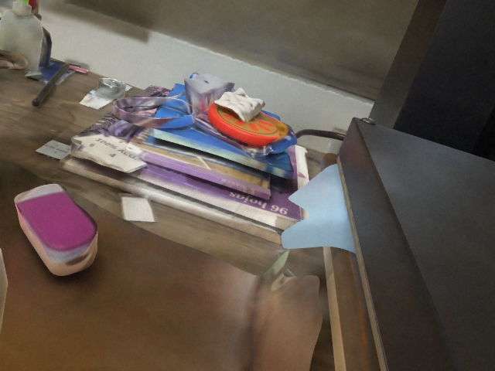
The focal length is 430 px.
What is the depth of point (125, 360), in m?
0.223
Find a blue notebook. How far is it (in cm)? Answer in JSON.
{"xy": [190, 137], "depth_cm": 38.7}
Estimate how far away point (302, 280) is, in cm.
25.5
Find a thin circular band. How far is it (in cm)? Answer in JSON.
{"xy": [137, 120], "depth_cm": 37.7}
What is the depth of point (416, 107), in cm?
40.9
